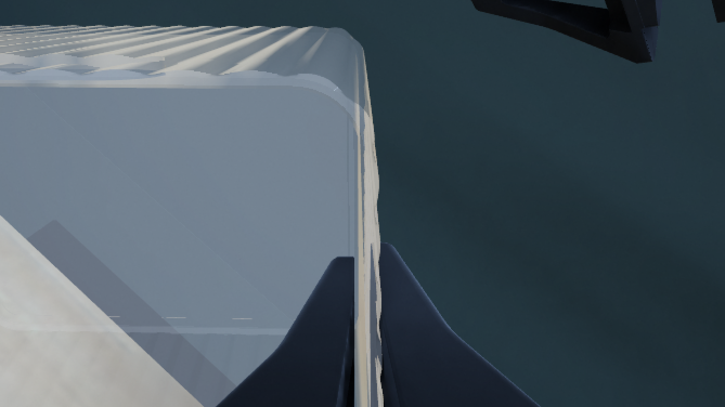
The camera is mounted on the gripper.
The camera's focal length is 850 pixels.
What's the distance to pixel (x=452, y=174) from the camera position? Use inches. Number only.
49.6
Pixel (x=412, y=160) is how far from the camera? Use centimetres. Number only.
125.9
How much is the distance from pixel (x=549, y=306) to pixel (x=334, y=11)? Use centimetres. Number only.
60.3
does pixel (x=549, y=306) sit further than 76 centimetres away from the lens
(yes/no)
yes
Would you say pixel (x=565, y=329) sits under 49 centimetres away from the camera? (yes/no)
no
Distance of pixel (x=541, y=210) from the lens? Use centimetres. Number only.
125.9
